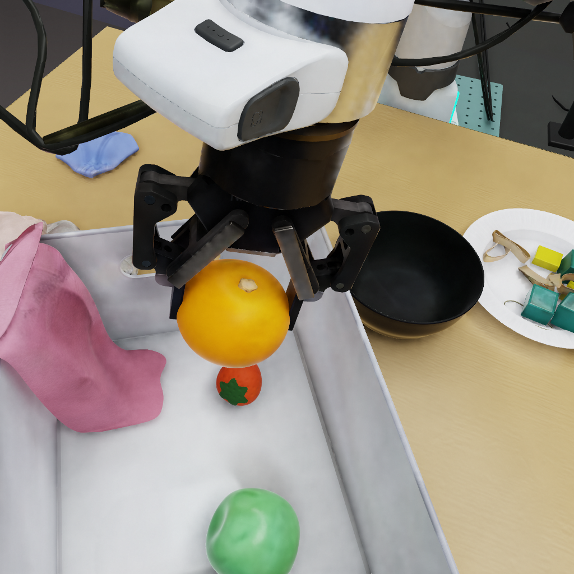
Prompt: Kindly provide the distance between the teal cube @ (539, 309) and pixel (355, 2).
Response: approx. 22.4 inches

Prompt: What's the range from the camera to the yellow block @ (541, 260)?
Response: approx. 30.8 inches

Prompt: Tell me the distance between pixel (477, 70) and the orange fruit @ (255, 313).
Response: approx. 44.5 inches

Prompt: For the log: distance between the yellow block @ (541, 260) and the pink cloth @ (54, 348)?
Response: approx. 23.5 inches

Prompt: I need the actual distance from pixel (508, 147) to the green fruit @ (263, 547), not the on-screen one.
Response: approx. 29.2 inches

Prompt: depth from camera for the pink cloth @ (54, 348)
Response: approx. 19.5 inches

